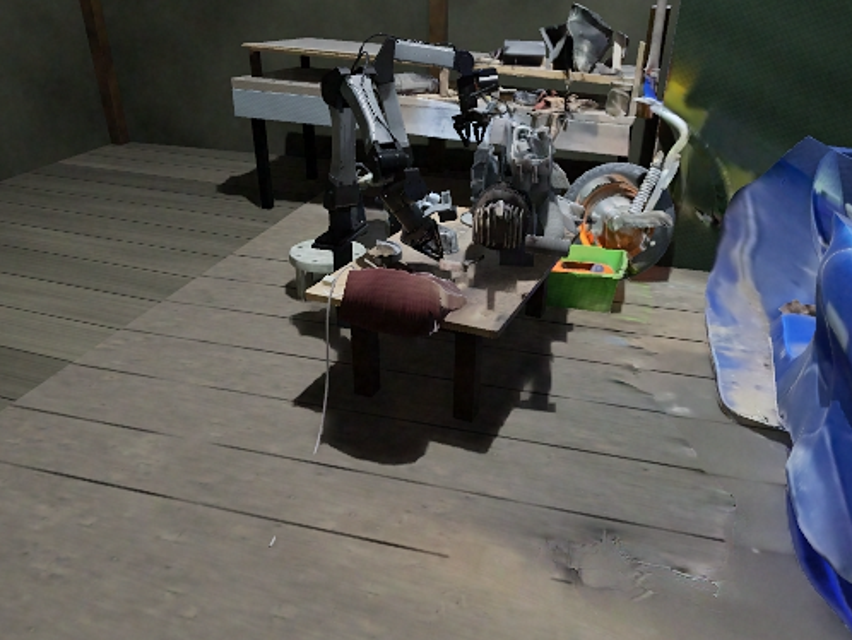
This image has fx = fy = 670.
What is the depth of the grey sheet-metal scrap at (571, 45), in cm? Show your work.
True span: about 22.7 cm
Endpoints: (549, 62), (604, 22)
Span in pixels = sqrt((604 - 549)^2 + (62 - 22)^2) = 68 px
Distance from the camera = focal length * true span / span in pixels = 670 * 22.7 / 68 = 223.7 cm
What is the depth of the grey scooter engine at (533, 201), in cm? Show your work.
True span: about 32.2 cm
Endpoints: (533, 128), (533, 266)
Span in pixels = 266 - 128 = 138 px
Distance from the camera = focal length * true span / span in pixels = 670 * 32.2 / 138 = 156.3 cm
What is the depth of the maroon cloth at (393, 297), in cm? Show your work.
True span: about 22.6 cm
Endpoints: (345, 287), (451, 311)
Span in pixels = sqrt((451 - 345)^2 + (311 - 287)^2) = 109 px
Distance from the camera = focal length * true span / span in pixels = 670 * 22.6 / 109 = 138.9 cm
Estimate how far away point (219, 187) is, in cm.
309.6
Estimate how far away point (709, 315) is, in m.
1.999
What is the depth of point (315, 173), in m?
3.212
